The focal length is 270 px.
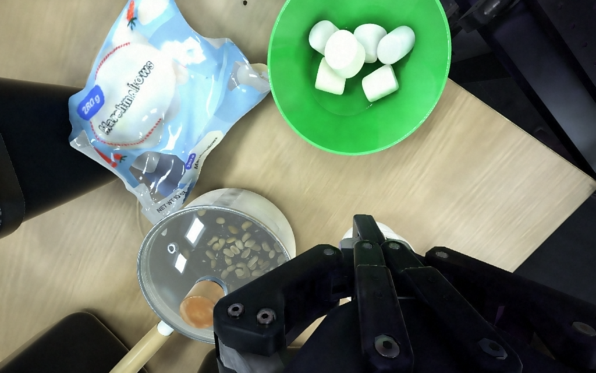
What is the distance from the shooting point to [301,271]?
103 millimetres

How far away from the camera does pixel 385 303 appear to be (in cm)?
8.0

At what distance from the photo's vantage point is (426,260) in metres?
0.116

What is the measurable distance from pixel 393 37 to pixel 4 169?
1.043 feet

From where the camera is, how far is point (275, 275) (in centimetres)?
10.1

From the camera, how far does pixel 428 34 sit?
24.3 centimetres

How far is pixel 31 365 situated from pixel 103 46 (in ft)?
1.217

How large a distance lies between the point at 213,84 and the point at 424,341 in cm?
25.6

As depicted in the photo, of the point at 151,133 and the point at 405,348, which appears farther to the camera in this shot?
the point at 151,133

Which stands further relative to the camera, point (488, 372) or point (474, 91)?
point (474, 91)

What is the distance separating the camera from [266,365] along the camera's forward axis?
76mm

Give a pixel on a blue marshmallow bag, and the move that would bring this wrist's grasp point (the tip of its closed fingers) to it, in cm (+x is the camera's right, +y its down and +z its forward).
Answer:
(144, 98), offset (-17.8, -10.5, 7.7)

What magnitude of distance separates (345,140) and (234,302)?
0.725ft

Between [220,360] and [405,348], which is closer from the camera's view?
[405,348]

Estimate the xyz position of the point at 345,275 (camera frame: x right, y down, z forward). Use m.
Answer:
(0.020, 0.038, 0.116)

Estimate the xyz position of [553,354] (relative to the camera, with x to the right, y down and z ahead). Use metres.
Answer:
(0.074, 0.049, 0.079)

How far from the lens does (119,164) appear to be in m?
0.262

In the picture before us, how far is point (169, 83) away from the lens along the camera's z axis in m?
0.249
